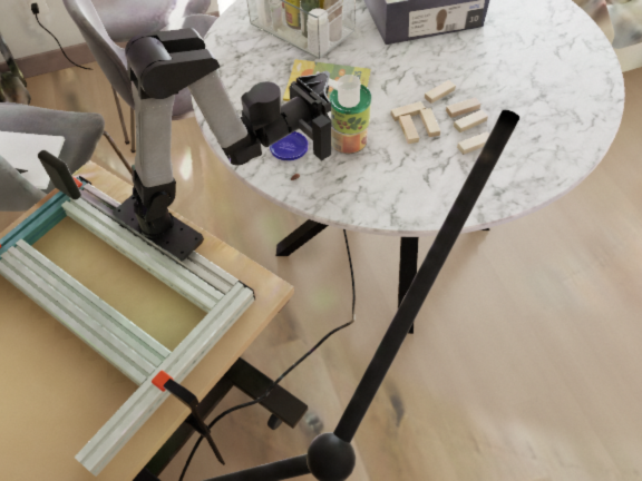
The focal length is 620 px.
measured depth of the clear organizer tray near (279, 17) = 5.1ft
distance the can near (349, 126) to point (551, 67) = 1.9ft
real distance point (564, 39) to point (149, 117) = 3.6ft
